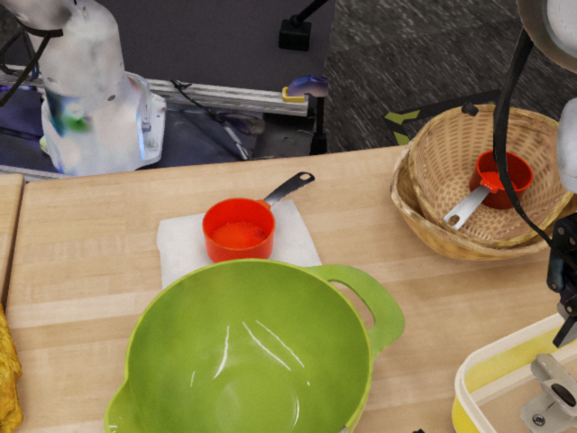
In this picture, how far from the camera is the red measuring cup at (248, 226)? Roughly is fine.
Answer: 0.72 m.
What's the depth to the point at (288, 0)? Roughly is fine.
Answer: 1.46 m.
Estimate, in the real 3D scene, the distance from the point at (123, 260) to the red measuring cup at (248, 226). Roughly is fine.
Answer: 0.13 m.
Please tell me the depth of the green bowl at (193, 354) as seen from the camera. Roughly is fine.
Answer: 0.59 m.
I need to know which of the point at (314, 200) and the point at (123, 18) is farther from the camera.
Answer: The point at (123, 18).
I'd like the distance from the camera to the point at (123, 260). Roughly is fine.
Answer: 0.69 m.
